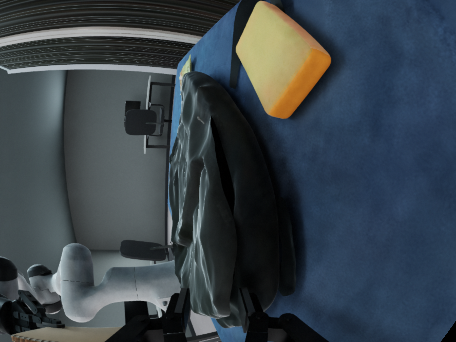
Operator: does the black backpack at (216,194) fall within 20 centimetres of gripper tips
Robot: Yes
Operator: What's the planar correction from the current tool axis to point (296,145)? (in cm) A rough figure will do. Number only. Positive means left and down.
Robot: (-7, -13)
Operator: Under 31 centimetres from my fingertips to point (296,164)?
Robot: Yes
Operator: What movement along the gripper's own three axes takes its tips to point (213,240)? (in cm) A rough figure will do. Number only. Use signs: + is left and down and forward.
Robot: (+0, -5, +1)
